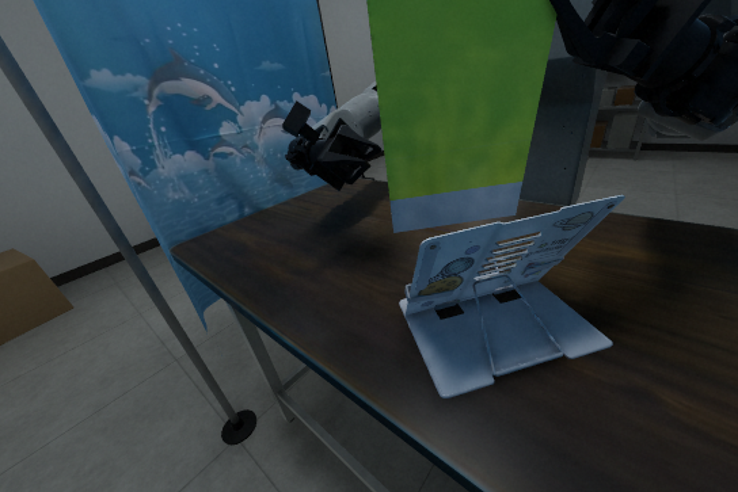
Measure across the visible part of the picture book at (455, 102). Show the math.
True size ~ 16.3 cm
Opposite edges: (380, 111), (541, 92)
Apparent size = sqrt((541 - 380)**2 + (111 - 92)**2) = 162 px
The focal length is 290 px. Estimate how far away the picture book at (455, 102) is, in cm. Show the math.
Distance from the camera = focal length * true size / apparent size = 290 * 16.3 / 162 = 29.2 cm
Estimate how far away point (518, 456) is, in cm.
25.1
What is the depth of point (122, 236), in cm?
67.8
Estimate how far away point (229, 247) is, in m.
0.675
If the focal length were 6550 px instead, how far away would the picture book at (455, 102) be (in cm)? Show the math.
Distance from the camera = focal length * true size / apparent size = 6550 * 16.3 / 162 = 659.0 cm
